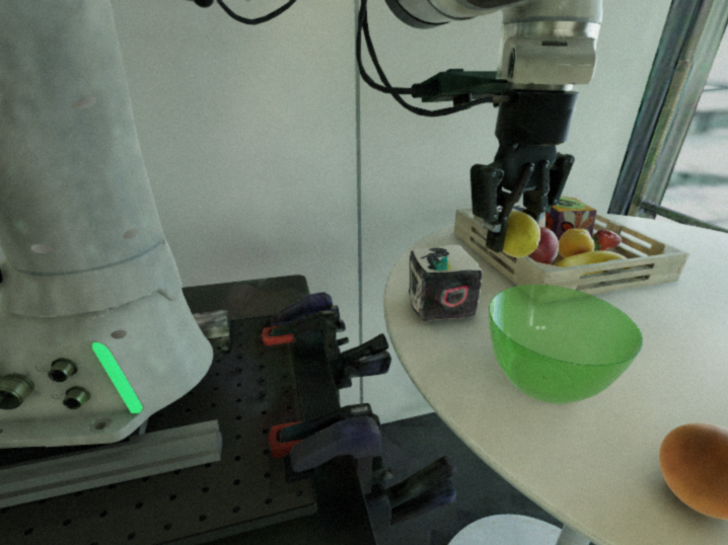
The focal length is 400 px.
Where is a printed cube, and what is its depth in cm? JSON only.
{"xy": [458, 285], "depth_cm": 54.1}
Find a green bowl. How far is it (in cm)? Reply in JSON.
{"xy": [580, 345], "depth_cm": 48.3}
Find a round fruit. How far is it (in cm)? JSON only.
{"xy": [708, 468], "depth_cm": 30.2}
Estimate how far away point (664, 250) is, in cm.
67.5
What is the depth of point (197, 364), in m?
0.40
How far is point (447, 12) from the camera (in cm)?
35.3
